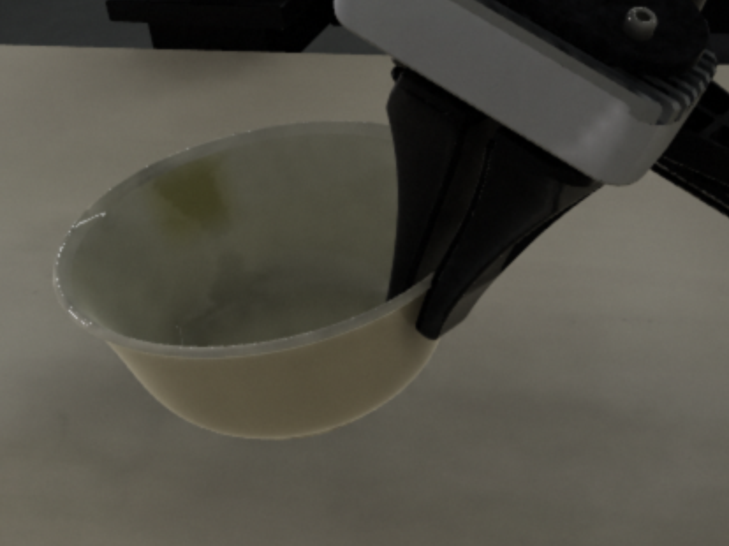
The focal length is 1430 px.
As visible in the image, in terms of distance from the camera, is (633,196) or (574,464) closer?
(574,464)

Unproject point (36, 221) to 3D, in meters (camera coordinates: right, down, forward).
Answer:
(-0.159, -0.025, 0.695)

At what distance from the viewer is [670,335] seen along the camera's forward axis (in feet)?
1.775

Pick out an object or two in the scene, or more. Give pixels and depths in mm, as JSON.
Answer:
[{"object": "pale bowl", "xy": [236, 342], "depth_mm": 457}]

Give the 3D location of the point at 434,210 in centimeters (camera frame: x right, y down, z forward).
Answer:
(1.8, -1.6, 36.6)

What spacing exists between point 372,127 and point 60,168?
0.326 meters

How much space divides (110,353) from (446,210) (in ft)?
0.823

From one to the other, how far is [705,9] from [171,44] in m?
0.316

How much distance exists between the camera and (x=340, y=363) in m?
0.381

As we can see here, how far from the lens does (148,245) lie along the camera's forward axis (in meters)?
0.455

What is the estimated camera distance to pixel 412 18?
27.3 centimetres

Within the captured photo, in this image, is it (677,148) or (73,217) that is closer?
(677,148)

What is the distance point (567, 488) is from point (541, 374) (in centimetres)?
6.7

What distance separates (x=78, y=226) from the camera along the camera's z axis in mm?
435

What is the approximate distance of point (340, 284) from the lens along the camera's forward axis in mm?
472

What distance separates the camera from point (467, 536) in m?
0.459

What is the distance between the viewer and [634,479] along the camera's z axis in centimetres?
47.2

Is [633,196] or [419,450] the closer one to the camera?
[419,450]
